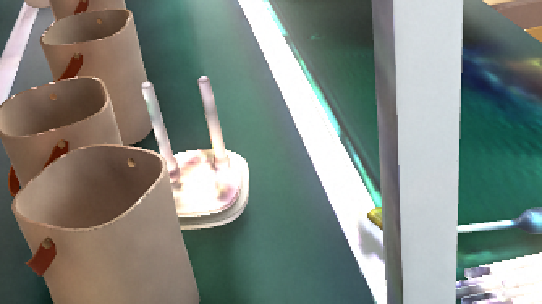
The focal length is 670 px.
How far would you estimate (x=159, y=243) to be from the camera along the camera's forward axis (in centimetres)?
49.6

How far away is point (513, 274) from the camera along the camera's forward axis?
0.541 meters

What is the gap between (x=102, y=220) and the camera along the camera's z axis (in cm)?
57.6

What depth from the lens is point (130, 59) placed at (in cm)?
77.7

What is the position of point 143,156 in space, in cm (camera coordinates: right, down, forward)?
(-10.2, 0.3, 52.7)

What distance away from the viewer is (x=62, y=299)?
50.5 centimetres

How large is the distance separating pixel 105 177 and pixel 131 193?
2.5 cm

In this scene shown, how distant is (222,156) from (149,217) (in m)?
0.180

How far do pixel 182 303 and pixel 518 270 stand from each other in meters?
0.270

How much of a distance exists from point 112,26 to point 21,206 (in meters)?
0.393

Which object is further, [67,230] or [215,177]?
[215,177]

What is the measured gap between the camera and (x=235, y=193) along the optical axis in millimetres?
648

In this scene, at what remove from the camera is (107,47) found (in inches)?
29.37

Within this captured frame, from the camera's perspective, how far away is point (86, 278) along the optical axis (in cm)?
47.4

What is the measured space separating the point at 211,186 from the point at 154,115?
94 mm

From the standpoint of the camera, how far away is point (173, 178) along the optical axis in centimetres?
66.6

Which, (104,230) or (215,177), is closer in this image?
(104,230)

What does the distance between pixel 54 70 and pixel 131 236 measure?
37.2 cm

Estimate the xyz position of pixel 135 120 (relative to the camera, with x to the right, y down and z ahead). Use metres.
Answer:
(-0.166, -0.038, 0.805)

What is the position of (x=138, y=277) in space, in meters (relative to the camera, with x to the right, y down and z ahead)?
(-0.097, 0.091, 0.484)
